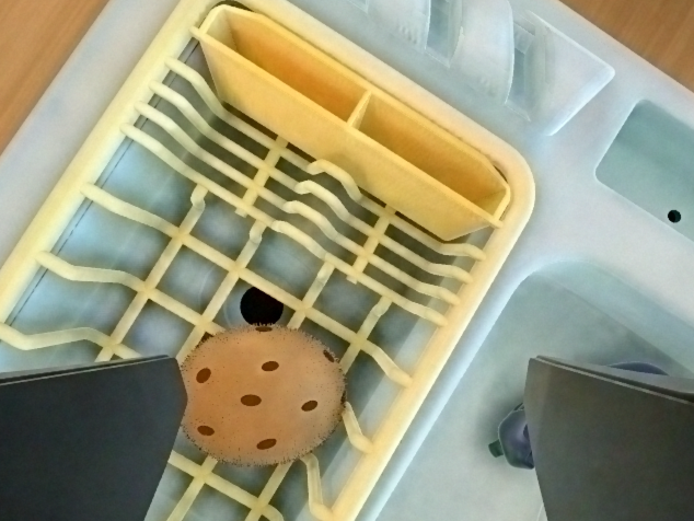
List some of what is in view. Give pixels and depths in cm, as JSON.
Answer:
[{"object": "brown cookie", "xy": [276, 379], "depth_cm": 23.7}, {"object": "yellow dish rack", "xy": [430, 140], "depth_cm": 22.5}]

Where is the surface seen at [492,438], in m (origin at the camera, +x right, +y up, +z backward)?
(0.061, -0.075, -0.281)

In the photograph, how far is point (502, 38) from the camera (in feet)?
0.679

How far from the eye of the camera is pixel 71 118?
22.3cm

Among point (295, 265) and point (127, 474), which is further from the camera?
point (295, 265)

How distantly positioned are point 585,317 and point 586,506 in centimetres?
21.1

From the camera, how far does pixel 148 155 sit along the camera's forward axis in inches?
9.61

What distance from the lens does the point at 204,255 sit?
0.267 meters

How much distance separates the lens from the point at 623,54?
0.226 metres

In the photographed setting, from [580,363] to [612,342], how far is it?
0.676 ft

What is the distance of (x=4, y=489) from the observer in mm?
76

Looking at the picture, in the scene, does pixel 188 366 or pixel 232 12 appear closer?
pixel 232 12

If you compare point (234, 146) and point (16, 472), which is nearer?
point (16, 472)

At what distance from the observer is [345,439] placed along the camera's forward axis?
272 mm

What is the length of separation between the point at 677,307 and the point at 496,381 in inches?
3.30

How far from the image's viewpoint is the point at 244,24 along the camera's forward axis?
223 millimetres

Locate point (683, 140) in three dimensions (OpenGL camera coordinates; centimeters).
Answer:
(12.2, 4.4, -23.7)
